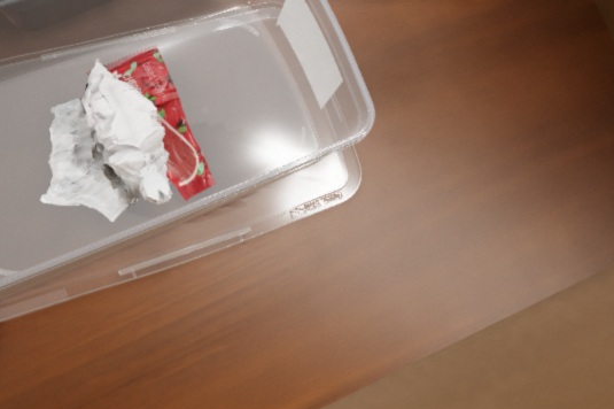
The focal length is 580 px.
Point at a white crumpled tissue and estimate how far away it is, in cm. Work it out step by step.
Location: (110, 120)
Opposite edges: (104, 214), (119, 80)
Span in pixels = √((119 − 104)² + (214 − 80)²) = 135 px
Actual span ≈ 10.1 cm
Depth = focal length × actual span ÷ span in pixels = 580 × 10.1 ÷ 135 = 43.4 cm
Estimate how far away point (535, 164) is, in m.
0.560
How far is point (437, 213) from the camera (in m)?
0.525
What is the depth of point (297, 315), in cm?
47.6
